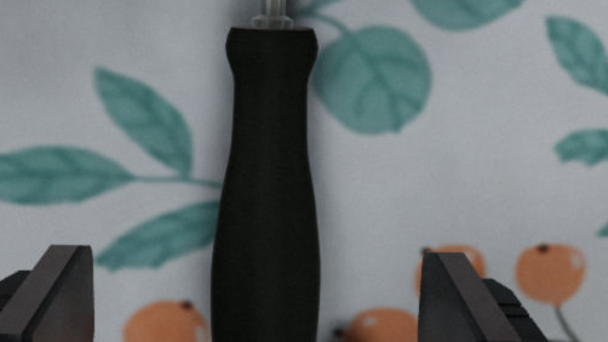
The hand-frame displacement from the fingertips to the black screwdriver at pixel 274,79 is 0 cm right, 3 cm up and 5 cm forward.
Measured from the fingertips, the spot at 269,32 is 6 cm away.
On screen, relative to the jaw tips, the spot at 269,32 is higher.
